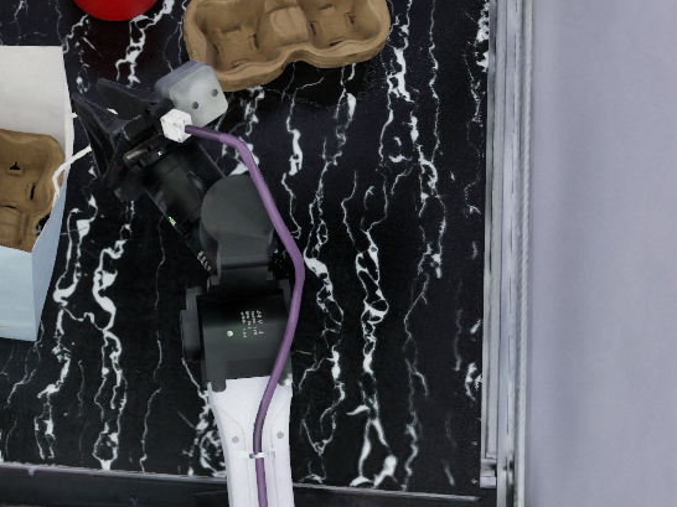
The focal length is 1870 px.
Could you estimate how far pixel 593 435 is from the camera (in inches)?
66.58

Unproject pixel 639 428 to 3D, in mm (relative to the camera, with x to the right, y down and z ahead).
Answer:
(247, 144, 1534)

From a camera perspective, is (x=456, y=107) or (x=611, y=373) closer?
(x=611, y=373)

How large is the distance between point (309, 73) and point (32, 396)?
0.464 metres

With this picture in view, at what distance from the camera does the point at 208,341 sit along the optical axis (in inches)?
55.92

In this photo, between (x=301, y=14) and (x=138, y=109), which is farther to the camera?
(x=301, y=14)

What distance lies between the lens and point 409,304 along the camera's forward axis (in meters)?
1.960

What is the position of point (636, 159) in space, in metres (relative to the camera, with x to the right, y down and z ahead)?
(0.258, -0.082, 1.620)

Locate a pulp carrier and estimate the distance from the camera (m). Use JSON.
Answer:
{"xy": [275, 20], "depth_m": 1.973}

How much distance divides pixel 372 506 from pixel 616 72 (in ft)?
1.671

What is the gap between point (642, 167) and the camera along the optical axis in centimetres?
159.7

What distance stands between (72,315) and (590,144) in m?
0.554

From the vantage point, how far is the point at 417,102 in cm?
203.7

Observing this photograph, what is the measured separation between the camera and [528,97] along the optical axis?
2.099 metres

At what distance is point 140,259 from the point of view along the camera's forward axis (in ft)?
6.368

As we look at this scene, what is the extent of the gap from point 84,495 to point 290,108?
47.3cm

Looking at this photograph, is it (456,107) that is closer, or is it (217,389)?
(217,389)

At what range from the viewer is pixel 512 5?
7.003 feet
